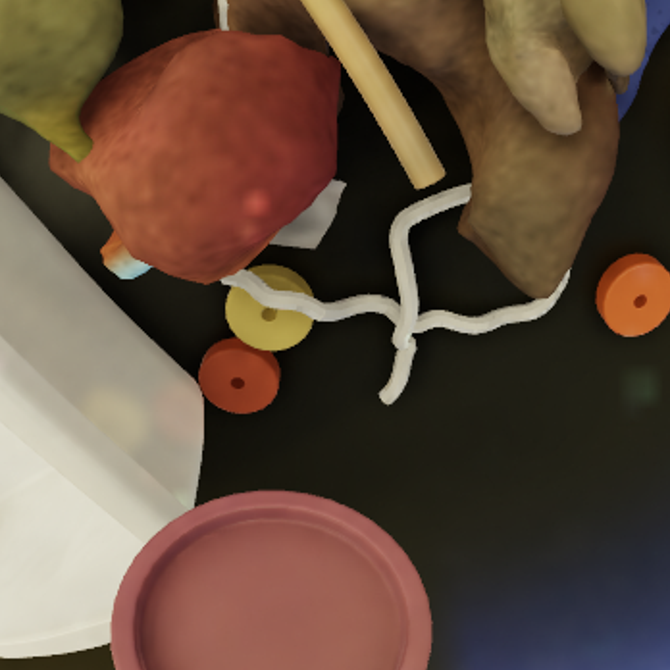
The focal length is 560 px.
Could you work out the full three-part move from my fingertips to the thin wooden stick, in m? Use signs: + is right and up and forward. [0.033, 0.088, 0.048]
